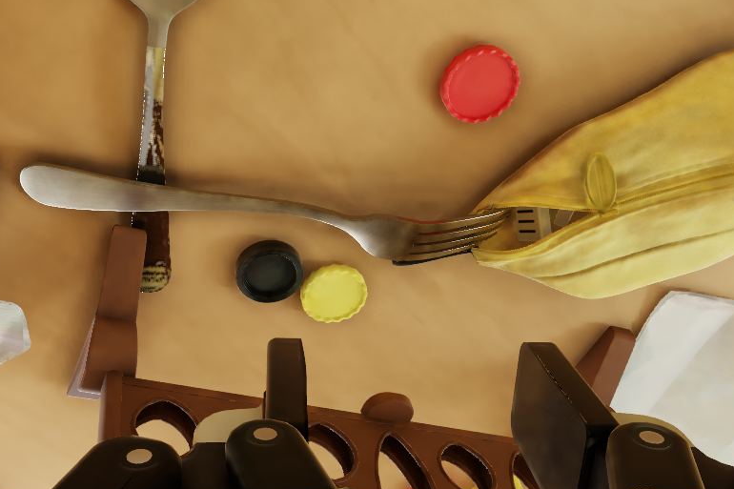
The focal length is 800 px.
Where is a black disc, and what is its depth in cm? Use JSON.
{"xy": [273, 278], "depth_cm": 37.3}
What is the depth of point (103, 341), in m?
0.34
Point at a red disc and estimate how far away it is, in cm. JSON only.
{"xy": [484, 91], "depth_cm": 32.8}
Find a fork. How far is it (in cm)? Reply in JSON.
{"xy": [419, 236], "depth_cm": 33.5}
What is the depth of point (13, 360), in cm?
38.8
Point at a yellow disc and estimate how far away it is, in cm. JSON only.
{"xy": [330, 287], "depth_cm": 38.1}
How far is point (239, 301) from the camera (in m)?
0.39
